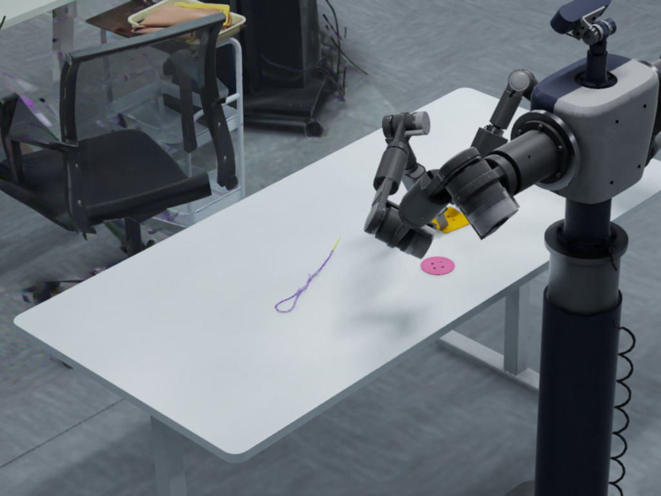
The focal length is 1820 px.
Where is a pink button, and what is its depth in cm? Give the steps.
Location: (448, 267)
Opposite edges: (420, 265), (455, 265)
Span in the image = 455 - 420 = 35 px
Physical span ≈ 8.2 cm
Depth = focal length * physical span / span in the image = 1820 * 8.2 / 35 = 426.4 cm
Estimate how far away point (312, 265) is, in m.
4.345
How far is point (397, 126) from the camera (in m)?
4.218
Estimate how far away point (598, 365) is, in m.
4.153
